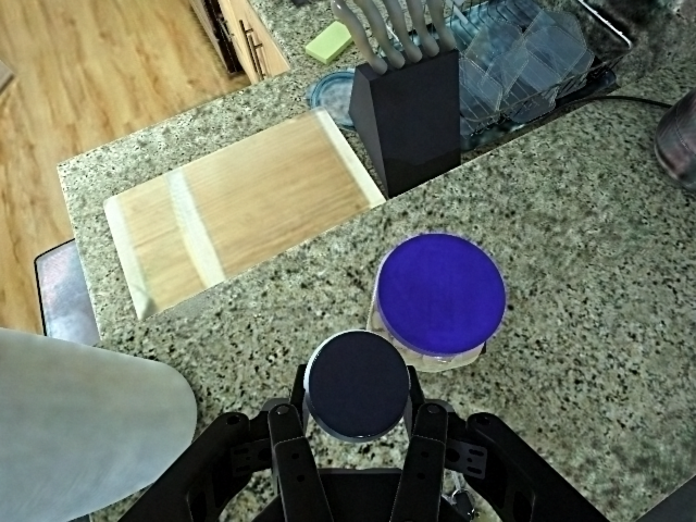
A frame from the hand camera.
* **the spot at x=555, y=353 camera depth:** 44.9 cm
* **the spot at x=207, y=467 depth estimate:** 11.4 cm
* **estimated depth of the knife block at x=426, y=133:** 61.3 cm
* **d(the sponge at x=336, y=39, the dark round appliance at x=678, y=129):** 68.8 cm
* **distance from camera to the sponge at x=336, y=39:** 81.0 cm
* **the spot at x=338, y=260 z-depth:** 50.1 cm
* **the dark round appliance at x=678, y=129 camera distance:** 50.9 cm
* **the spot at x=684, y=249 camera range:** 50.0 cm
